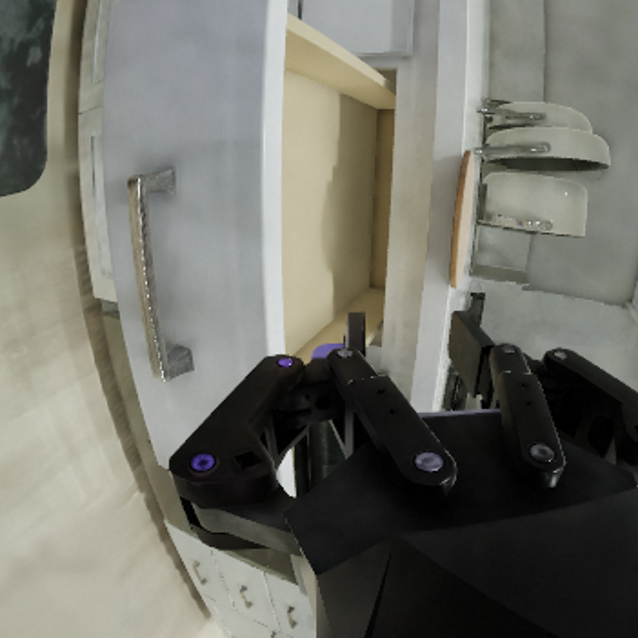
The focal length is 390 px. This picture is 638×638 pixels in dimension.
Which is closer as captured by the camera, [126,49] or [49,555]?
[126,49]

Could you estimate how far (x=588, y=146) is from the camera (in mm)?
594

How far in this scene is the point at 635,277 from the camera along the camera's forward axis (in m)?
0.870

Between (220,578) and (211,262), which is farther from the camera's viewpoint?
(220,578)

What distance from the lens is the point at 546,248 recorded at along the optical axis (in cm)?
97.2

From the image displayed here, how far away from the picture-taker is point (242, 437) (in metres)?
0.089

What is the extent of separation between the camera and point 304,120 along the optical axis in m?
0.432

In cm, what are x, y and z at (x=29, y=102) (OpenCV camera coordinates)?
(-17.4, -12.5, 16.5)

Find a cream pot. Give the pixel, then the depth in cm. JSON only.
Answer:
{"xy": [524, 206], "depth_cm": 71.1}

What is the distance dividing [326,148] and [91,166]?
1.903 ft

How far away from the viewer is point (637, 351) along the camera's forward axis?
0.912 meters

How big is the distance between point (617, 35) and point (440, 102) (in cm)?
86.8

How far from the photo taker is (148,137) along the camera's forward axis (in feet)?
0.776

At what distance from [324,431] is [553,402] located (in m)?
0.597

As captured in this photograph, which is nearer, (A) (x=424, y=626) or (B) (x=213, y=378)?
(A) (x=424, y=626)

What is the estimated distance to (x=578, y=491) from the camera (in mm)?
67

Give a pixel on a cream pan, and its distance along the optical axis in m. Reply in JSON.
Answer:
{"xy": [568, 146], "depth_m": 0.601}

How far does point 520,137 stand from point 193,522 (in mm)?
820

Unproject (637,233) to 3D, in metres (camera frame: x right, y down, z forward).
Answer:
(0.882, -0.244, 0.830)
